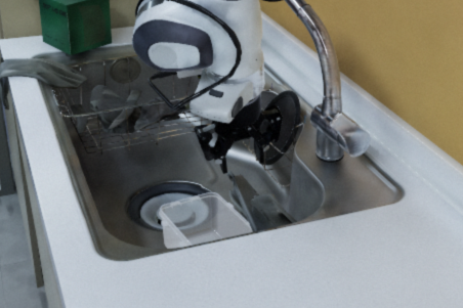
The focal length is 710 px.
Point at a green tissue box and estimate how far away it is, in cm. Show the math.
Position in the image: (87, 30)
Endpoints: (41, 23), (110, 19)
Span in pixels = sqrt((110 - 41)^2 + (23 - 19)^2) = 69 px
Actual span ≈ 16.4 cm
Distance = focal length * actual span / span in pixels = 710 * 16.4 / 69 = 168.8 cm
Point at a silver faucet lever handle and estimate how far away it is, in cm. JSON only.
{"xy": [359, 137], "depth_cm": 115.9}
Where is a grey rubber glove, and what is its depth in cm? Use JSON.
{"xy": [67, 80], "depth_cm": 156.8}
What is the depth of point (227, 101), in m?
1.00
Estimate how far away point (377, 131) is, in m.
1.31
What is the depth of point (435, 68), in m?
1.14
